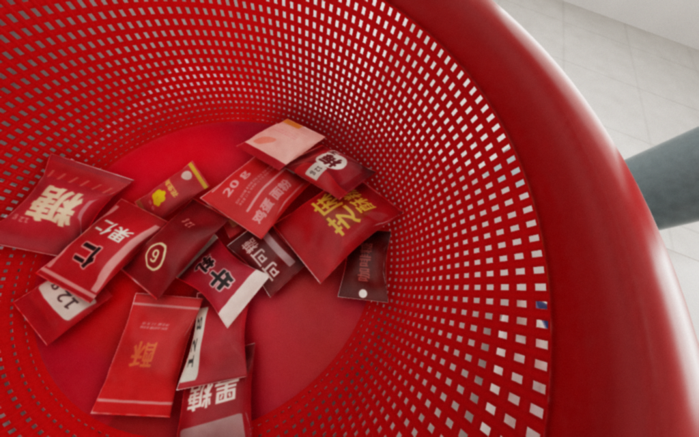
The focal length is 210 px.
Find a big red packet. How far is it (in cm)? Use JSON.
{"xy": [319, 229], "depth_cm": 14.8}
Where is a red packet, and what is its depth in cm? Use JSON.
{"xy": [261, 200], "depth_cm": 15.4}
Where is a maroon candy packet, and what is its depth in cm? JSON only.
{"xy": [191, 220], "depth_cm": 15.1}
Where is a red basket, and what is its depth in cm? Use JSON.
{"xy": [631, 295], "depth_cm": 5.3}
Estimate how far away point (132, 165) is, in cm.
17.3
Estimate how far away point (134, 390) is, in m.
0.118
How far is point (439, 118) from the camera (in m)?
0.121
